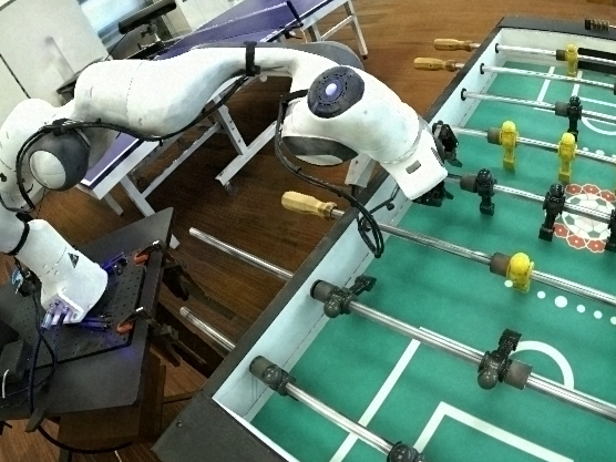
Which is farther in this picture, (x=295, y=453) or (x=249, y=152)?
(x=249, y=152)

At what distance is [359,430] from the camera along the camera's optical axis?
42.4 cm

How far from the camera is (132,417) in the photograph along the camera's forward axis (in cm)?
120.7

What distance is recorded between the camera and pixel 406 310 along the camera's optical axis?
610 millimetres

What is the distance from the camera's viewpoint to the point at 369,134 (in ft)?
1.47

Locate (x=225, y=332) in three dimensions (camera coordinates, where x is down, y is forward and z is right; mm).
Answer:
(448, 1681, -366)

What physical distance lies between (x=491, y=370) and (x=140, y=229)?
997mm

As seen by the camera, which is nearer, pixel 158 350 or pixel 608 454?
pixel 608 454

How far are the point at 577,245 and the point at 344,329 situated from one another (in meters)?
0.43

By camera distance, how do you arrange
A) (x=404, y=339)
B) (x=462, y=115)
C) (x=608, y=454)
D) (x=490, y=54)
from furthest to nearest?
1. (x=490, y=54)
2. (x=462, y=115)
3. (x=404, y=339)
4. (x=608, y=454)

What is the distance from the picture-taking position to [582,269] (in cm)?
53.3

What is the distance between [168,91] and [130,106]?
57mm

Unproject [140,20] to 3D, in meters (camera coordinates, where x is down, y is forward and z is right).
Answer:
(-0.581, 0.915, -0.460)

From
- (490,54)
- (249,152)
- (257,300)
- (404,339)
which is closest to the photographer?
(404,339)

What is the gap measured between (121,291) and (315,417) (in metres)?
0.62

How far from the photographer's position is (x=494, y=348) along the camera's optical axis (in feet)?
1.68

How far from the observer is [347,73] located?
1.382 feet

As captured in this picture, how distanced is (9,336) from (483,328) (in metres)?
1.23

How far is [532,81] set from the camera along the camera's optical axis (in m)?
0.93

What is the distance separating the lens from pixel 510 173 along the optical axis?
0.73m

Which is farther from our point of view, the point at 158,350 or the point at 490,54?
the point at 490,54

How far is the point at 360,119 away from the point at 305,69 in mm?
145

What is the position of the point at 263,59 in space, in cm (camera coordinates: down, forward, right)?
(-24.2, 51.9, -6.3)
